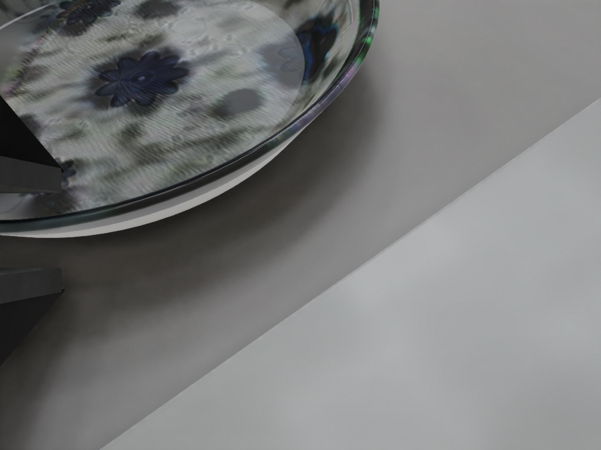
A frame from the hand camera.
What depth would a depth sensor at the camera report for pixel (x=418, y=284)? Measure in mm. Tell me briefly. The camera is separated from pixel (x=418, y=284) by 111 millimeters.
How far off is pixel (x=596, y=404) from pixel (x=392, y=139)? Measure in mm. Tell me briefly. From pixel (x=392, y=139) to pixel (x=596, y=404) it is 122 millimeters.
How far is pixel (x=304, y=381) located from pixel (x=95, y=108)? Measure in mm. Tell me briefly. The straight-line distance between pixel (x=304, y=381) and pixel (x=95, y=108) is 151 millimeters.
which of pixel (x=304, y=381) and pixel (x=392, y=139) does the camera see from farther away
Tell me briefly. Comparing pixel (x=392, y=139) and pixel (x=304, y=381), the more distant object is pixel (x=392, y=139).
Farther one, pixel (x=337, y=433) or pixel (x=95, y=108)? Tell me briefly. Of pixel (x=337, y=433) and pixel (x=95, y=108), the one sitting further away is pixel (x=95, y=108).
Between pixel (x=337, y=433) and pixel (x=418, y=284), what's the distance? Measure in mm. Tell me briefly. The estimated distance from pixel (x=418, y=284) to pixel (x=337, y=433) is 31 millimeters.
